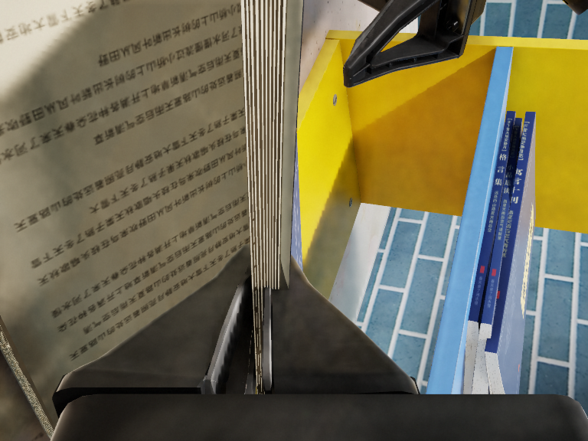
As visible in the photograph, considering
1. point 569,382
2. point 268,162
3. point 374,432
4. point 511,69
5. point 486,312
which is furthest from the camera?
point 569,382

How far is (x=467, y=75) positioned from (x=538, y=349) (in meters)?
0.39

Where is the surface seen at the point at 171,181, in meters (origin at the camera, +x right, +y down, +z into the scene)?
(-0.043, -0.014, 0.210)

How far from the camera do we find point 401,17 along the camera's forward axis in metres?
0.27

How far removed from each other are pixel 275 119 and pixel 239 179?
0.14m

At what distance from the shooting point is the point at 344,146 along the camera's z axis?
1.754 ft

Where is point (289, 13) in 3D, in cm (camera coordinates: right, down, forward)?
(-0.1, -3.2, 9.3)

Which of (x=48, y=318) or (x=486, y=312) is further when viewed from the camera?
(x=486, y=312)

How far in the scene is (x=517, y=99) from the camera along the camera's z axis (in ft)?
1.54

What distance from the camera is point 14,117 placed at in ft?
0.52

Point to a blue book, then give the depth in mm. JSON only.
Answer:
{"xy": [508, 305], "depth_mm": 371}

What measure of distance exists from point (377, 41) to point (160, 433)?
0.23 m

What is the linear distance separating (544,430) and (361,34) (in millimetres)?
223

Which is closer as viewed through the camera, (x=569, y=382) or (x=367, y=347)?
(x=367, y=347)

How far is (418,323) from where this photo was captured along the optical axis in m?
0.76

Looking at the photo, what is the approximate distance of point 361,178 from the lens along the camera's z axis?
1.964 ft

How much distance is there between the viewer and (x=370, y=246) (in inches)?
30.09

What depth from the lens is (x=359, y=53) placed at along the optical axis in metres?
0.27
